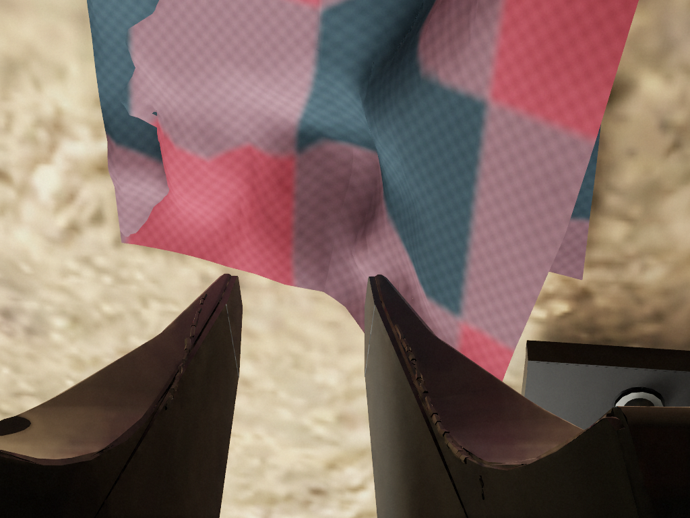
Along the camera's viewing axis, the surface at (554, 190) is 159 millimeters out.
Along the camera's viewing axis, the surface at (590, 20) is 140 millimeters out.
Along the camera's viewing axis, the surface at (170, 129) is 239 millimeters out.
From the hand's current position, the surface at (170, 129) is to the left.
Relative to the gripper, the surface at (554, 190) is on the right.
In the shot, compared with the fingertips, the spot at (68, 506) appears lower.
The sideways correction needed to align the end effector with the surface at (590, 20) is 50 millimeters right.
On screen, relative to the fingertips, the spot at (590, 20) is higher.
